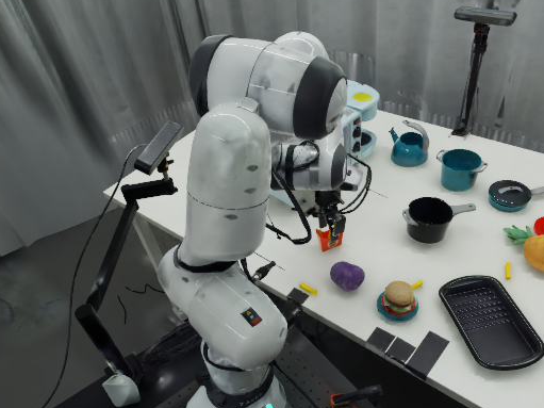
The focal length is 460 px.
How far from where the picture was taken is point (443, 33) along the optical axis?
1.67m

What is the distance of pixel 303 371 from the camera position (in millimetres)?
982

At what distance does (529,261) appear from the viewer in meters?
1.12

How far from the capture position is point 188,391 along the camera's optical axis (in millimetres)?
978

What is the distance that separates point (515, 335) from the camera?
99.8cm

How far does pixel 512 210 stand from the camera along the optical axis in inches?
50.51

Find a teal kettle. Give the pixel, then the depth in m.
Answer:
(411, 143), 1.579 m

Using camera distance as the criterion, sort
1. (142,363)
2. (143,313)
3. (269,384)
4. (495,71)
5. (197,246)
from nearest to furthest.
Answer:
(197,246), (269,384), (142,363), (495,71), (143,313)

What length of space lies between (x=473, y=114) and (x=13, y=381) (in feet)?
7.32

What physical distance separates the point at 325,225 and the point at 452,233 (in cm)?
35.7

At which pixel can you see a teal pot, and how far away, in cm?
[467,166], 143.3 cm

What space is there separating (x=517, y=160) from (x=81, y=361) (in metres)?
1.93

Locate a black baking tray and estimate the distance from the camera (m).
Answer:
(492,337), 1.002 m

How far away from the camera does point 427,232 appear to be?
3.943 feet

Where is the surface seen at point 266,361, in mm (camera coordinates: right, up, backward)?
(-8, -224, -625)

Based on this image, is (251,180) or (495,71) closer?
(251,180)

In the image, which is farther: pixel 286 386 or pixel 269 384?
pixel 286 386

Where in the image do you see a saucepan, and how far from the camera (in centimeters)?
(424,211), 129.4 centimeters

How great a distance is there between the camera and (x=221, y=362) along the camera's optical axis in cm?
68.2

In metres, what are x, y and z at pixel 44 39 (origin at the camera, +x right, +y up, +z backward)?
(-1.067, 0.754, -2.227)

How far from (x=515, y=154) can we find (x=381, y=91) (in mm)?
668
